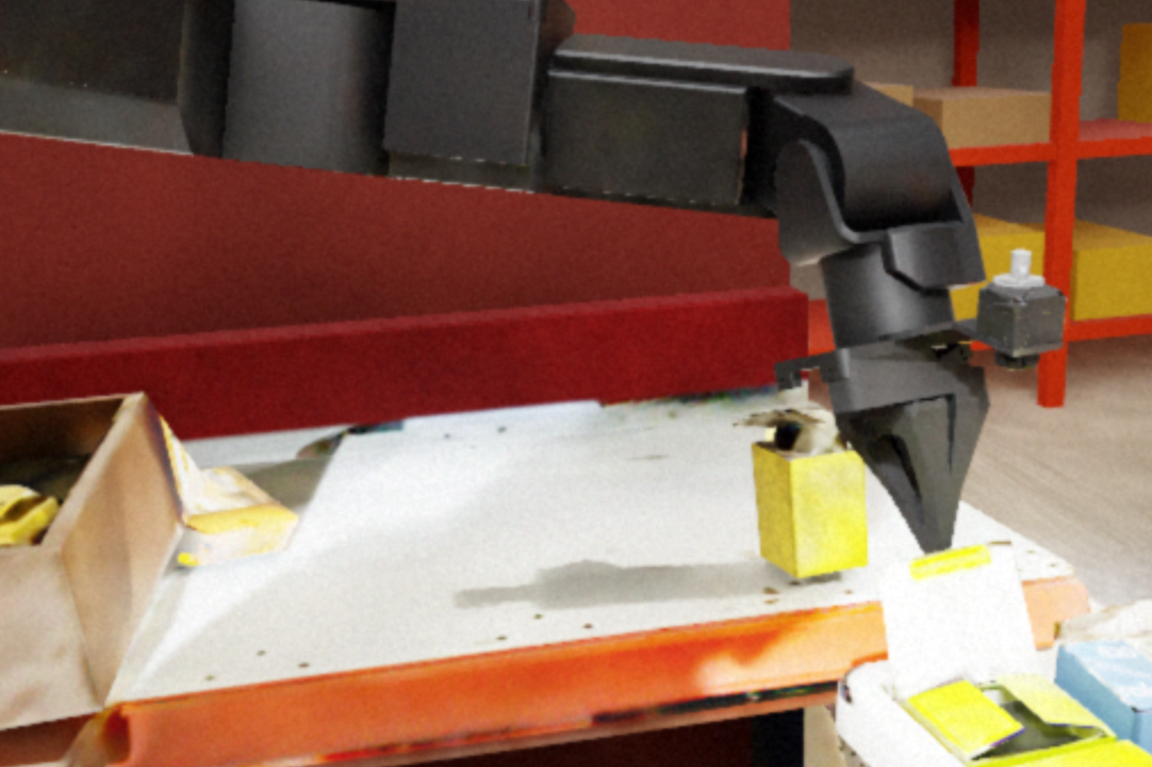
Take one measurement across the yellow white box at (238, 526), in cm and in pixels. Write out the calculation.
Physical size: about 7.0 cm
Opposite edges: (193, 510), (286, 543)
Size in pixels = sqrt((286 - 193)^2 + (543 - 510)^2) = 99 px
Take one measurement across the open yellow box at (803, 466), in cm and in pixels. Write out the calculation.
Physical size: about 10.4 cm
Opposite edges: (791, 407), (826, 572)
Size in pixels = sqrt((826 - 791)^2 + (572 - 407)^2) = 169 px
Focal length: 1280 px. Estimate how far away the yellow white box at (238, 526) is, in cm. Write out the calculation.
Distance = focal length * physical size / size in pixels = 1280 * 7.0 / 99 = 90.5 cm
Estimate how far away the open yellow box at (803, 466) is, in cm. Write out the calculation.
Distance = focal length * physical size / size in pixels = 1280 * 10.4 / 169 = 78.8 cm
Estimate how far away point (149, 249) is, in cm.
107.1
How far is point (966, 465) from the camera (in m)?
0.580
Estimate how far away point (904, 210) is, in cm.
59.2
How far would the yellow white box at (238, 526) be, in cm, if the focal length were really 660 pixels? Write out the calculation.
Distance = focal length * physical size / size in pixels = 660 * 7.0 / 99 = 46.7 cm
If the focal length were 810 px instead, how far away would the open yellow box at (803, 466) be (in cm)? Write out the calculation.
Distance = focal length * physical size / size in pixels = 810 * 10.4 / 169 = 49.8 cm
